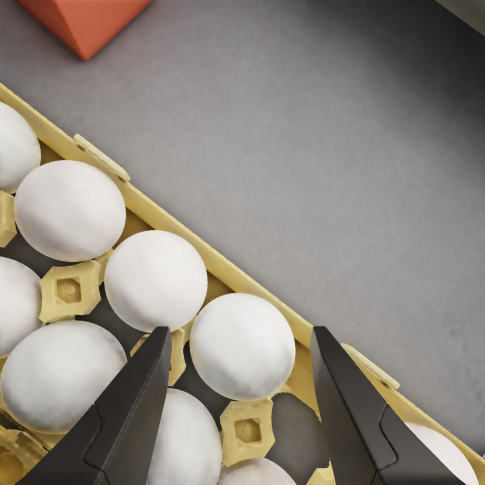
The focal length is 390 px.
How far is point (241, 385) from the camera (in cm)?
13.0
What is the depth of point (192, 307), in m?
0.138
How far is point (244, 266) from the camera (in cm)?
18.8
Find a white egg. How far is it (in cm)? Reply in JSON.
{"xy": [247, 335], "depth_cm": 13.1}
